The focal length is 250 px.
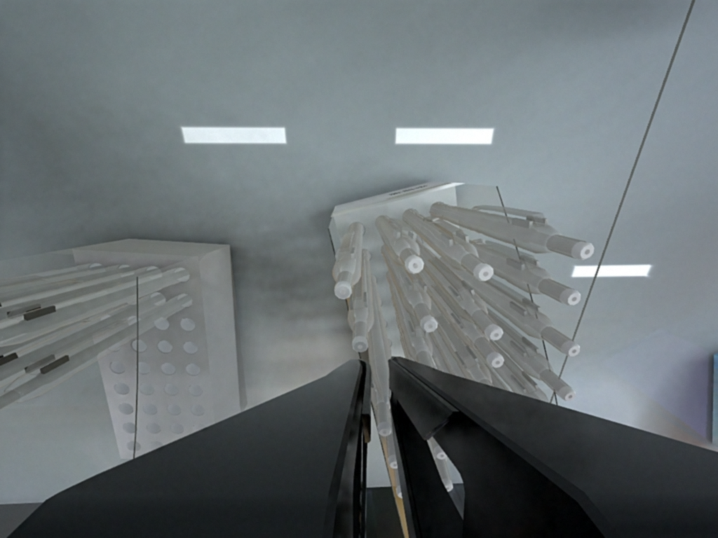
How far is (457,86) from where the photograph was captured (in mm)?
165

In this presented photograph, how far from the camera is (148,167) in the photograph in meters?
0.18

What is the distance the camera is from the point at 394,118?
0.560 feet

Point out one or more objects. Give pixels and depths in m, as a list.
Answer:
- pen [26,322]: 0.081 m

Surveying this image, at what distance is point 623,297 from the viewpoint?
229mm

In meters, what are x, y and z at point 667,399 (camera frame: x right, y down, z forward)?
(0.349, 0.148, 0.279)

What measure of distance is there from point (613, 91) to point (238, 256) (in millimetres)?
297

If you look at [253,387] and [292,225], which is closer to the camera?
[292,225]

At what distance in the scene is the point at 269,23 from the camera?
15.0cm

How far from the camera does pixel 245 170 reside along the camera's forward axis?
179 mm

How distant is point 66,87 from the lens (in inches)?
6.21

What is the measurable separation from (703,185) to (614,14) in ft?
0.50

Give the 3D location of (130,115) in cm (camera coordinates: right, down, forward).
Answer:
(-15.2, -10.2, 16.4)

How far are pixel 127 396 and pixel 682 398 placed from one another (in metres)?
0.55

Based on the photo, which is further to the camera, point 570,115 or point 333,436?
point 570,115

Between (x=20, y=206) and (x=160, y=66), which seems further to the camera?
(x=20, y=206)

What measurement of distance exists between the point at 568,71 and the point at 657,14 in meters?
0.06

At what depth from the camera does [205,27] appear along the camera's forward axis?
150 millimetres
